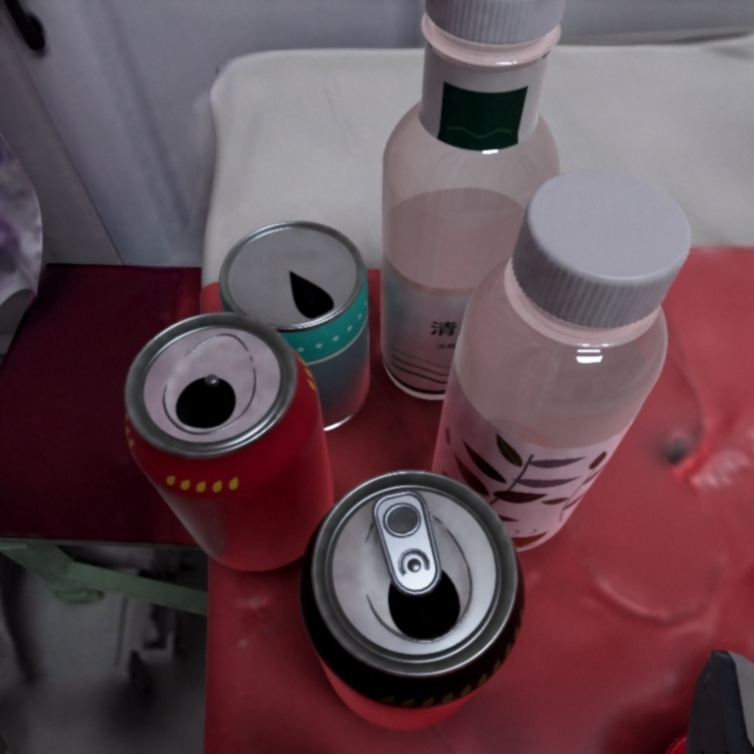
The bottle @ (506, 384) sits 11 cm from the gripper's fingertips.
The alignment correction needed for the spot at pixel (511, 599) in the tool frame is 4 cm right and 6 cm down.
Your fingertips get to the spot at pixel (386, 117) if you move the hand 1 cm right, 5 cm up and 44 cm forward.
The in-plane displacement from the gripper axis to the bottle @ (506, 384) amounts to 4 cm right and 1 cm down.
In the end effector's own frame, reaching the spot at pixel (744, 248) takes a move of 24 cm right, 2 cm down and 33 cm forward.
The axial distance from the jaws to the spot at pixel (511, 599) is 7 cm.
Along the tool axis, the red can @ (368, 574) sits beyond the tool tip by 7 cm.
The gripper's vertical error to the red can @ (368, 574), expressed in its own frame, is 6 cm down.
